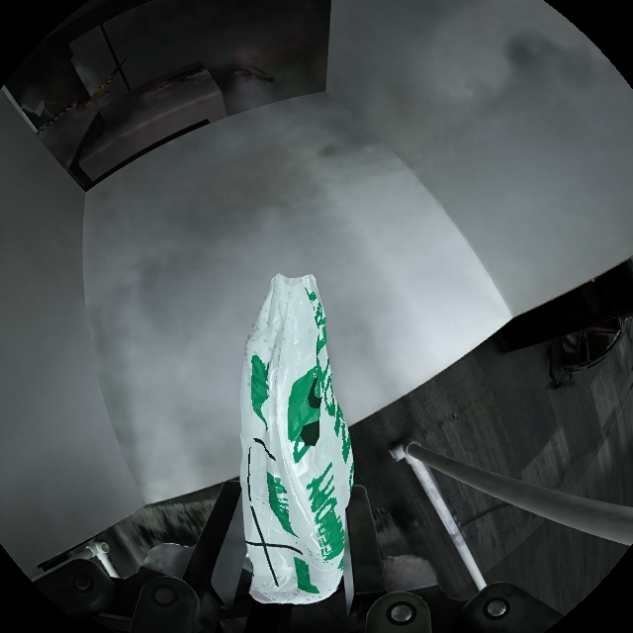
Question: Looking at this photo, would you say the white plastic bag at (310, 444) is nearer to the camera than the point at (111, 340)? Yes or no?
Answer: yes

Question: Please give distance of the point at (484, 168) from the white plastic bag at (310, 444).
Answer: The 3D distance between the point at (484, 168) and the white plastic bag at (310, 444) comes to 176 mm.

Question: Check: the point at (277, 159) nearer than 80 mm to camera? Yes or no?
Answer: no

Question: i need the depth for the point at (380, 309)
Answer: The camera depth at the point at (380, 309) is 159 mm.

